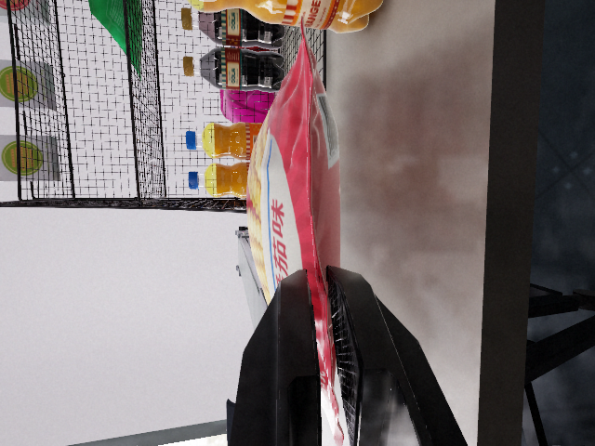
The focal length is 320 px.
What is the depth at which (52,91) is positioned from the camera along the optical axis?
0.466 metres

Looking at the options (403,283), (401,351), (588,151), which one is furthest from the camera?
(588,151)

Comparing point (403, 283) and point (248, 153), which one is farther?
point (248, 153)

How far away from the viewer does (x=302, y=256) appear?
11.1 cm

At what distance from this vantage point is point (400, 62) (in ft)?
0.639

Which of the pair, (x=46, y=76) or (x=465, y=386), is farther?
(x=46, y=76)

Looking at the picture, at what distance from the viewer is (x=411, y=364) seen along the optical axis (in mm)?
63

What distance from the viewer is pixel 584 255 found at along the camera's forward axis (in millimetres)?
808

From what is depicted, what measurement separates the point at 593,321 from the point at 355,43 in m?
0.726

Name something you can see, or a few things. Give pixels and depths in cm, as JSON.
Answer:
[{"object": "orange juice bottle", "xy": [223, 176], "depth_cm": 51.3}, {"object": "black wire rack", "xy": [72, 200], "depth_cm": 52.9}, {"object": "cola bottle", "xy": [230, 61], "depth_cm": 48.8}]

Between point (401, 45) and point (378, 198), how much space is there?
9.6 centimetres

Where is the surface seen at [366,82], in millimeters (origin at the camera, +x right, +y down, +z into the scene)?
(52, -105, 240)

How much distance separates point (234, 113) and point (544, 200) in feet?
2.863

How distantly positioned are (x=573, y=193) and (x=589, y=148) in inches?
4.55

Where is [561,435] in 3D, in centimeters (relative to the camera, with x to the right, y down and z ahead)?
(72.2, 58.2, 88.1)

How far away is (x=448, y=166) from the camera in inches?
6.16

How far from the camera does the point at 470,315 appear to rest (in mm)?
146

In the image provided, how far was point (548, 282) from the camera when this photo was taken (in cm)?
90.1
